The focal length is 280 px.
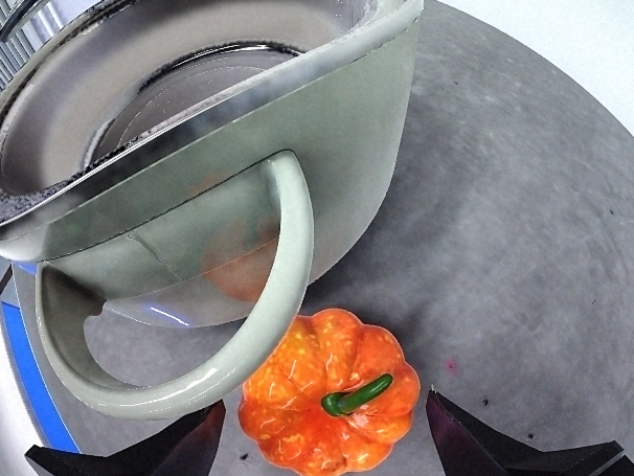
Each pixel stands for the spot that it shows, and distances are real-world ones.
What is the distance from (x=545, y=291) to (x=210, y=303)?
0.696ft

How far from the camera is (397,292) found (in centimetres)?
15.9

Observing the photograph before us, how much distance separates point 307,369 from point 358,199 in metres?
0.064

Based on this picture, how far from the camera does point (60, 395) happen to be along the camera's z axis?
5.05 inches

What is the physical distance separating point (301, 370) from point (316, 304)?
0.215 feet

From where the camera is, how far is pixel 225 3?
15.5 cm

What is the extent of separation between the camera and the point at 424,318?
5.97 inches

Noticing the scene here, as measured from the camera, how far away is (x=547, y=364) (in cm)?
13.1

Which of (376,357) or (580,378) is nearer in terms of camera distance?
(376,357)

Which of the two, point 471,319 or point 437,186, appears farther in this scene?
point 437,186

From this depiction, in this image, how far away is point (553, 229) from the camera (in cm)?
17.0

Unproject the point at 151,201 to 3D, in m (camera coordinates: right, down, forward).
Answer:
(-0.029, -0.006, 0.043)

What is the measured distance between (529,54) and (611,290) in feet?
1.270

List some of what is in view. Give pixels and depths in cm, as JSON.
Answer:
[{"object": "orange pumpkin", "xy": [348, 422], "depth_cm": 9.1}, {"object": "green pot", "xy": [246, 118], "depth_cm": 4.1}]

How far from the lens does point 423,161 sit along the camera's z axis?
0.197m

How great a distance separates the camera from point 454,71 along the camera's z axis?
25.0 centimetres

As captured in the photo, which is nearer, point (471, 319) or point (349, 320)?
point (349, 320)

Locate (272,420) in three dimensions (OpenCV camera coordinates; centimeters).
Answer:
(-1.7, 6.7, 8.7)
